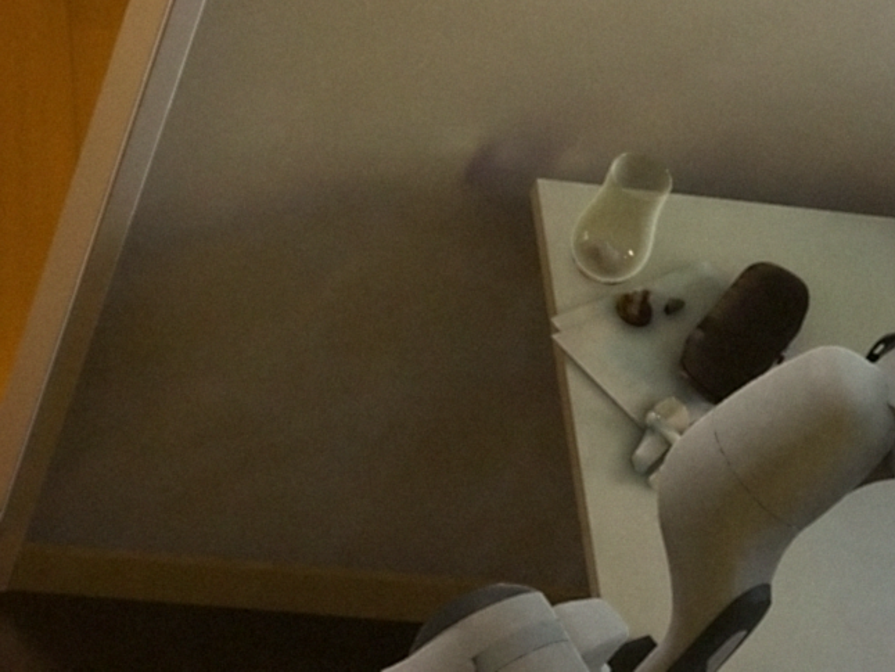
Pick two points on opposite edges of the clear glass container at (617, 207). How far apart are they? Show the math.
True span ≈ 6.3 cm
Edges: (589, 203), (653, 235)
Span in the image = √((653 - 589)² + (235 - 203)²) = 72 px
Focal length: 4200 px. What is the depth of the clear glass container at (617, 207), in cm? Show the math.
Depth = focal length × true span / span in the image = 4200 × 6.3 / 72 = 367.5 cm
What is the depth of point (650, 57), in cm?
378.7
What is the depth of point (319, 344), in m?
4.035
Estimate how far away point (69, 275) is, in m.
3.956
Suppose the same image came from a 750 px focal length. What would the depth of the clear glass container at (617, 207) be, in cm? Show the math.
Depth = focal length × true span / span in the image = 750 × 6.3 / 72 = 65.6 cm
